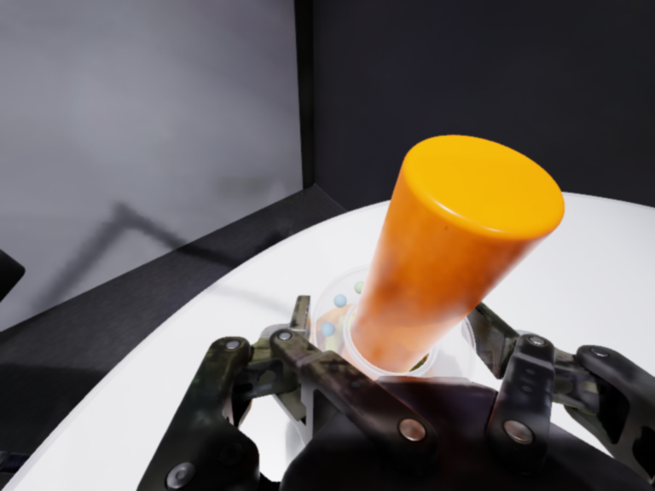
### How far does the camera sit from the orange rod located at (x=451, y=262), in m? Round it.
around 0.07 m

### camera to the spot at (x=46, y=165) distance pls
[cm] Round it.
around 108 cm

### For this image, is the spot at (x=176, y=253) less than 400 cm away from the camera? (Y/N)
Y

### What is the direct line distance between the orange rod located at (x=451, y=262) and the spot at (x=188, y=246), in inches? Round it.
around 72 in

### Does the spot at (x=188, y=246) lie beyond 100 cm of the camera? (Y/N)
Y

